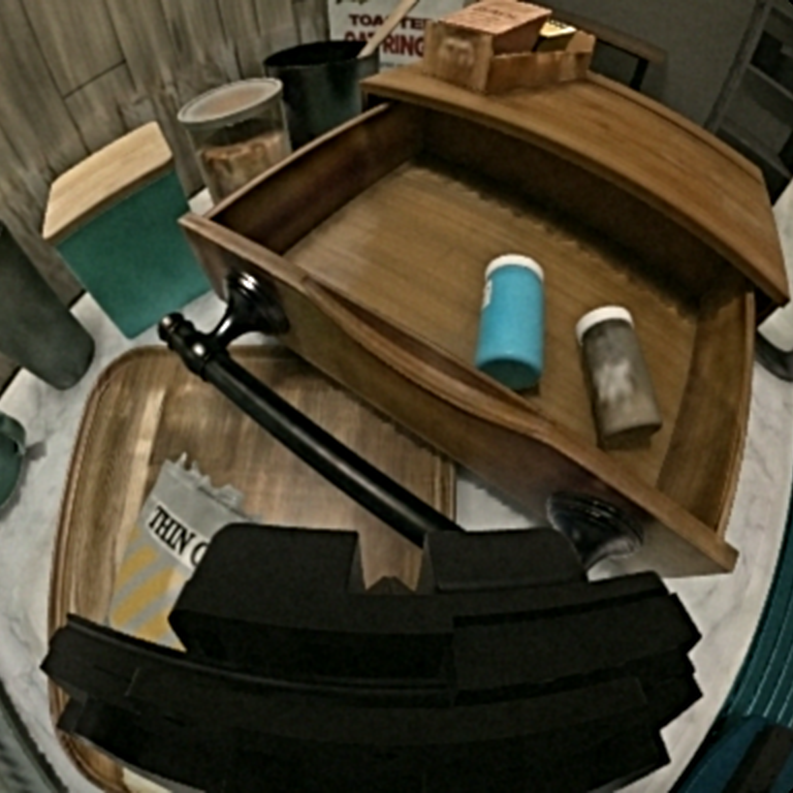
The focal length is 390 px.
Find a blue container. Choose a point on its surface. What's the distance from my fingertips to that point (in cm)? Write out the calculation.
Where the fingertips would meet: at (388, 584), depth: about 14.7 cm
Blue container: at (513, 335), depth: about 21.3 cm
Forward = object depth - fingertip depth = 21.3 - 14.7 = 6.6 cm
Right of the fingertips: about 7.1 cm
Down from the fingertips: about -11.2 cm
Straight-line distance = sqrt(forward^2 + right^2 + down^2) = sqrt(6.6^2 + 7.1^2 + (-11.2)^2) = 14.8 cm
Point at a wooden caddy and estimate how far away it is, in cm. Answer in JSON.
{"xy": [498, 73], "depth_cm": 23.6}
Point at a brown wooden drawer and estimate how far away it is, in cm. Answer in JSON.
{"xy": [358, 230], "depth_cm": 31.0}
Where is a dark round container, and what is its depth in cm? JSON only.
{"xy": [34, 329], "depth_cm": 22.3}
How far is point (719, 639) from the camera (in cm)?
19.3
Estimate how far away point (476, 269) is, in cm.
29.0
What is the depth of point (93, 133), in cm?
24.9
